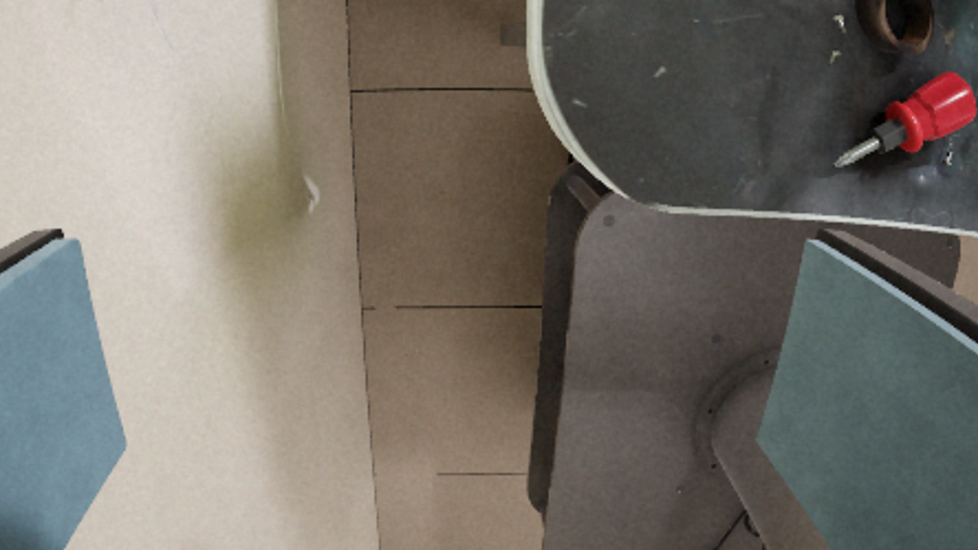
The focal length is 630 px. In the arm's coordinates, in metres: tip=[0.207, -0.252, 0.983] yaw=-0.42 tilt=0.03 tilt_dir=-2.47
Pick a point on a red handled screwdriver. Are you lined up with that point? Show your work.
Red handled screwdriver: pixel (957, 100)
Where the gripper would land: (433, 60)
Gap right in the image: about 0.252 m
Gap up in the image: about 0.040 m, after correcting for the viewing angle (in raw pixels, the point is below the landing spot)
Image right, in the arm's axes = (cos(yaw), sin(yaw)) = (cos(-0.42), sin(-0.42)) = (0.913, -0.408)
Image up, in the arm's axes = (-sin(yaw), cos(yaw)) = (0.408, 0.913)
Move = gap right * image right + gap up * image up = 0.252 * (0.913, -0.408) + 0.040 * (0.408, 0.913) = (0.246, -0.066) m
Target = tip + move = (0.207, -0.252) + (0.246, -0.066) = (0.453, -0.318) m
Distance to move = sqrt(0.246^2 + (-0.066)^2) = 0.255 m
Lined up (within 0.02 m)? 0.255 >= 0.02, so no
